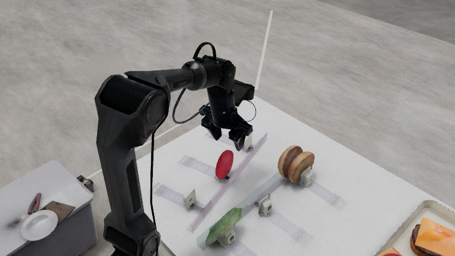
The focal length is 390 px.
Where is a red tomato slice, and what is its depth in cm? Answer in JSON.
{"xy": [224, 160], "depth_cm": 101.9}
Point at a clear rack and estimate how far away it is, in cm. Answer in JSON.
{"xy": [172, 196], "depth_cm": 100.6}
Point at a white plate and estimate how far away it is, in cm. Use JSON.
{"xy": [37, 224], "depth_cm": 149.5}
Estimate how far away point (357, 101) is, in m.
2.61
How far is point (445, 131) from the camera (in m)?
2.34
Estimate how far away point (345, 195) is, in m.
1.00
